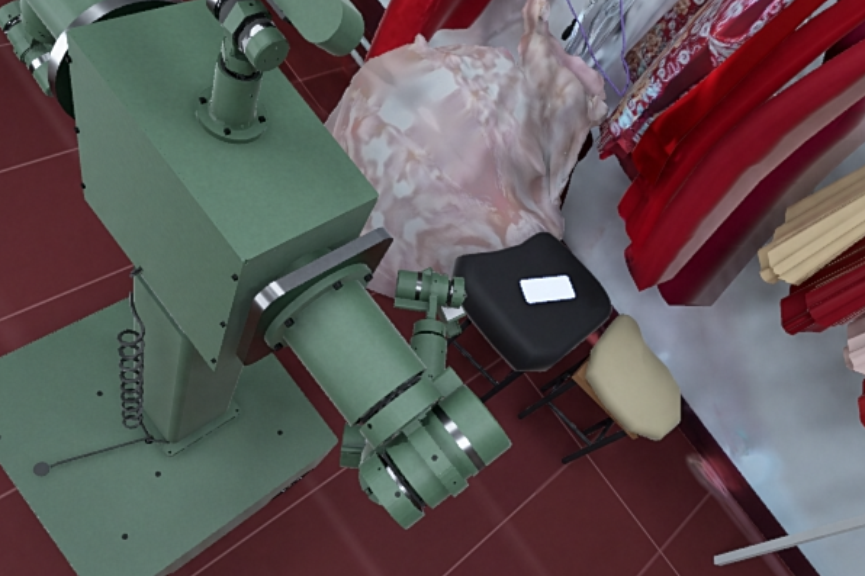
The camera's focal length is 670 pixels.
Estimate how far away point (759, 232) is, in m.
1.665
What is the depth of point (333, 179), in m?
0.710
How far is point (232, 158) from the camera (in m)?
0.672
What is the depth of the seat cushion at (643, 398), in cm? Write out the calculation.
Physical size: about 31.2 cm
Endpoints: (601, 336), (667, 433)
Size in pixels = sqrt((667 - 601)^2 + (433 - 336)^2) = 117 px
Depth = focal length * physical size / size in pixels = 670 * 31.2 / 117 = 178.7 cm
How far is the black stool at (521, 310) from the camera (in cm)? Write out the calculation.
Physical size: about 34.3 cm
Endpoints: (486, 252), (554, 364)
Size in pixels = sqrt((554 - 486)^2 + (364 - 252)^2) = 131 px
Depth = focal length * physical size / size in pixels = 670 * 34.3 / 131 = 175.4 cm
